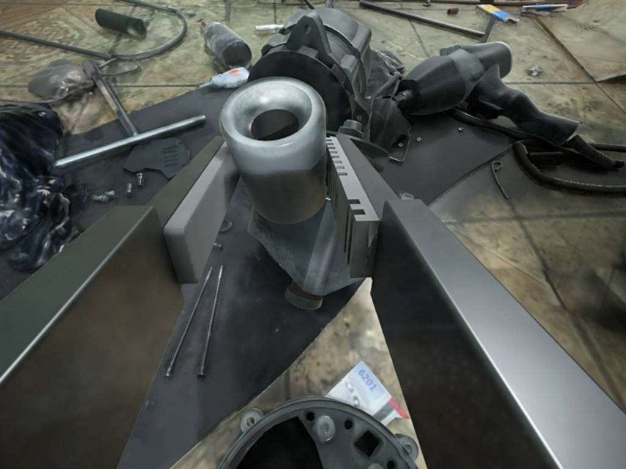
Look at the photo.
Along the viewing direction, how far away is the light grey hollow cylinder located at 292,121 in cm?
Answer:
8.2 cm
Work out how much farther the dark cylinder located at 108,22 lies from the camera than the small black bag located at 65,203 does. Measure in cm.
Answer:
23.7 cm
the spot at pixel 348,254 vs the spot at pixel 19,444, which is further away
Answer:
The spot at pixel 348,254
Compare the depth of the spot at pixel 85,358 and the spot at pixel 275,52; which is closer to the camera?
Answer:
The spot at pixel 85,358
